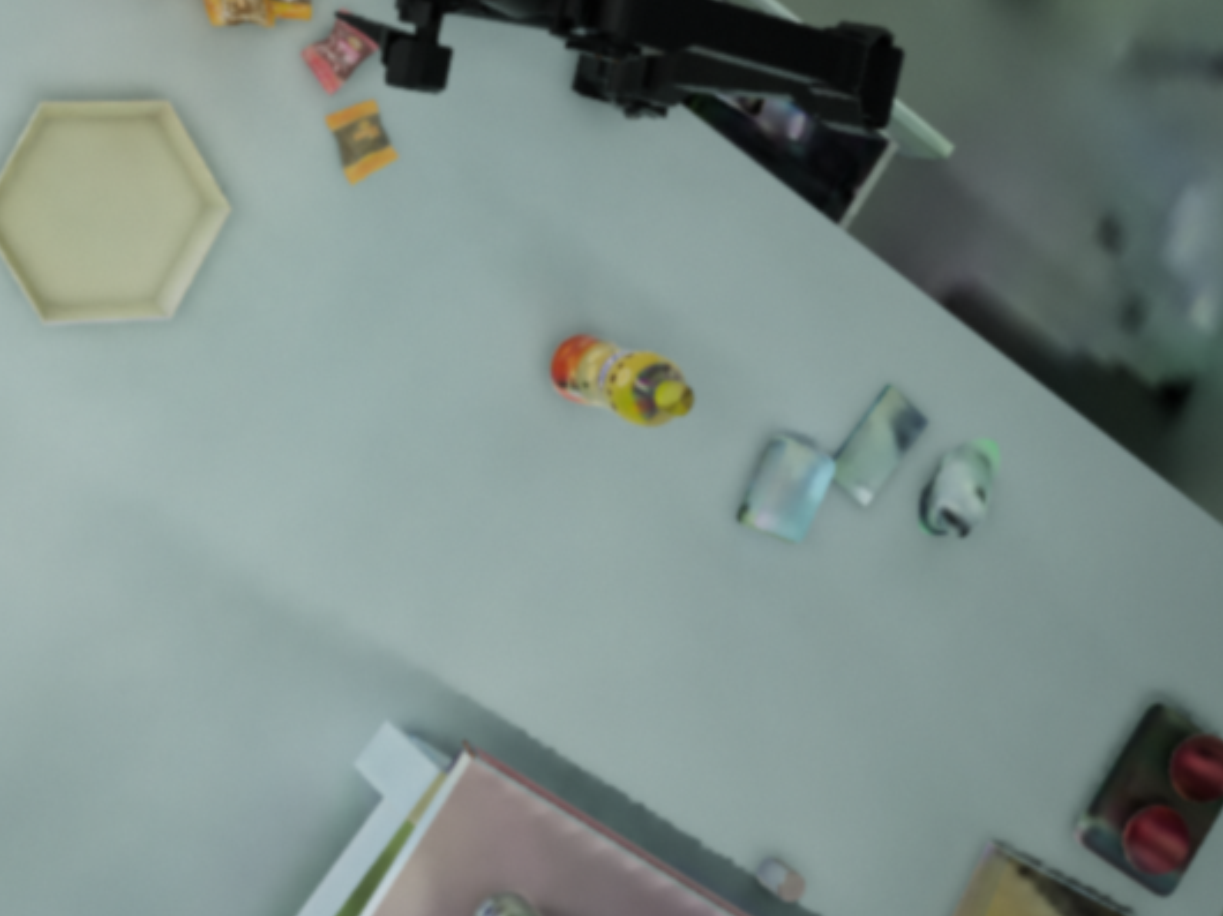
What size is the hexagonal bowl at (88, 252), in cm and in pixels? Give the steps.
Physical span ~ 23.0 cm
Opposite edges: (42, 322), (166, 101)
Span in pixels = sqrt((166 - 42)**2 + (322 - 101)**2) = 253 px
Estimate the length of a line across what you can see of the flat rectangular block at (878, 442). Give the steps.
Physical span ~ 11.6 cm
Opposite edges: (844, 489), (909, 402)
Span in pixels = sqrt((909 - 844)**2 + (489 - 402)**2) = 109 px
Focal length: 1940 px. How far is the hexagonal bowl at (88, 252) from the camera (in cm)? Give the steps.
Depth = focal length * physical span / span in pixels = 1940 * 23.0 / 253 = 176.4 cm
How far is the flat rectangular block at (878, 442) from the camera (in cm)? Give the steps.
Depth = focal length * physical span / span in pixels = 1940 * 11.6 / 109 = 206.5 cm
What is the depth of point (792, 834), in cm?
207.2
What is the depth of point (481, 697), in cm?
194.9
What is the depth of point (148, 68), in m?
1.792
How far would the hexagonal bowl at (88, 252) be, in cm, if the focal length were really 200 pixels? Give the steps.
Depth = focal length * physical span / span in pixels = 200 * 23.0 / 253 = 18.2 cm
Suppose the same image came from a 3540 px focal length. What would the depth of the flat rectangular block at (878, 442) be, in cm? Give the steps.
Depth = focal length * physical span / span in pixels = 3540 * 11.6 / 109 = 376.7 cm
